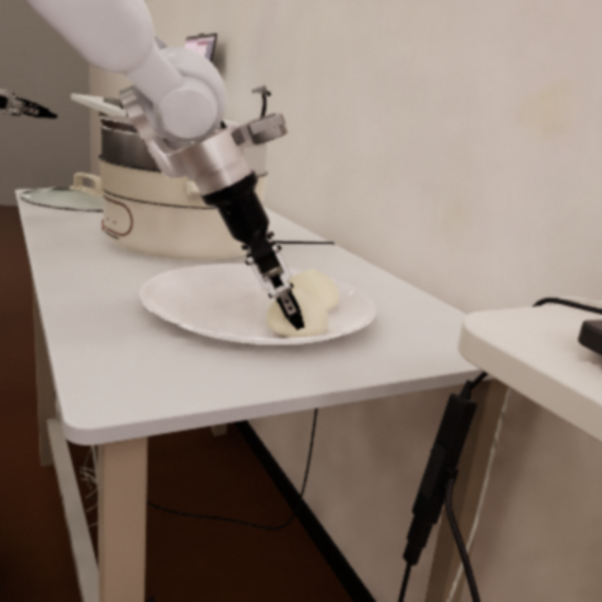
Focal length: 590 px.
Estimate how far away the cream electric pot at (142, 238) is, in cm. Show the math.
True size ~ 9.3 cm
Edges: (169, 258), (177, 206)
Apparent size = sqrt((177 - 169)**2 + (258 - 206)**2) = 53 px
Distance from the camera = focal length * true size / apparent size = 590 * 9.3 / 53 = 103.5 cm
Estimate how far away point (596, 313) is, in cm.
51.0
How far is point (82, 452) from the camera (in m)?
1.69
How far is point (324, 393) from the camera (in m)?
0.61
